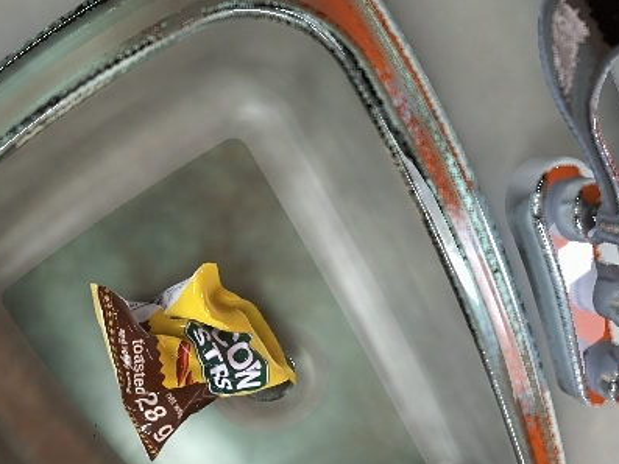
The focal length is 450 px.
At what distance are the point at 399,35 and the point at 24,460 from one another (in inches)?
13.85

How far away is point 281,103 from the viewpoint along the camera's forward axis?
27.9cm

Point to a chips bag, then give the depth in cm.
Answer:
[211, 357], 25.0 cm

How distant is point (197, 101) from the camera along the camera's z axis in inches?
10.64

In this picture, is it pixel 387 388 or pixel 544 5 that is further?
pixel 387 388

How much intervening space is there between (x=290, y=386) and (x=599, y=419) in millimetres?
234

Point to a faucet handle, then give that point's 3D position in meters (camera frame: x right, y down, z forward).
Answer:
[569,5], at (0.079, -0.071, 0.111)

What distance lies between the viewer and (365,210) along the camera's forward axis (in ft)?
0.926

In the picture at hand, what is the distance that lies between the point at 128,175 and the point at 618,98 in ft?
1.019

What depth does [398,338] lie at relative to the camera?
1.060 ft

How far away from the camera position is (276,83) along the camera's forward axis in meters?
0.269

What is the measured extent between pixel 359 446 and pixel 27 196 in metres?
0.311

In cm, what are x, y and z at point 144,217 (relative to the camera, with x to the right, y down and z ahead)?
(-10.9, -1.1, 28.5)

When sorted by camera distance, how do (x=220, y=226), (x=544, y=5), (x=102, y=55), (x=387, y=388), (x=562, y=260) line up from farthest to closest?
(x=387, y=388) > (x=220, y=226) > (x=562, y=260) > (x=102, y=55) > (x=544, y=5)

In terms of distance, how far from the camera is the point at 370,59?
0.619 feet

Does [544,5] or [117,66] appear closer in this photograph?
[544,5]

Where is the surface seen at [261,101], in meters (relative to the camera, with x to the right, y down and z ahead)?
(-0.030, -0.084, 0.282)

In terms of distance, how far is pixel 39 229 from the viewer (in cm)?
26.5

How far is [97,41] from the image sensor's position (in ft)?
0.539
